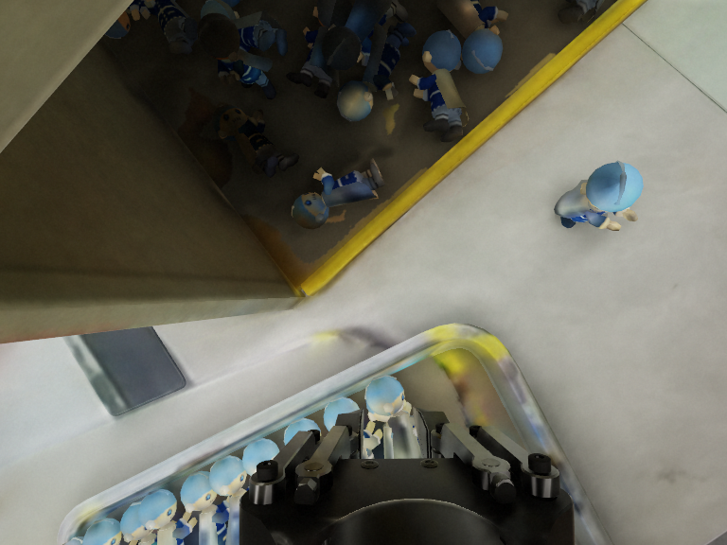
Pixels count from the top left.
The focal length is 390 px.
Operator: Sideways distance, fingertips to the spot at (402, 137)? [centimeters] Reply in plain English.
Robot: 1.1cm right.
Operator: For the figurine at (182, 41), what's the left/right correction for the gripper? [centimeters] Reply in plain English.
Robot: Roughly 14.8cm left for the figurine at (182, 41).
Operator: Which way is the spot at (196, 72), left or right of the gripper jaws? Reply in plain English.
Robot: That's left.
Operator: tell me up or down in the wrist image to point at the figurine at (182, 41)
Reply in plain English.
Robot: Up in the wrist-cam view.
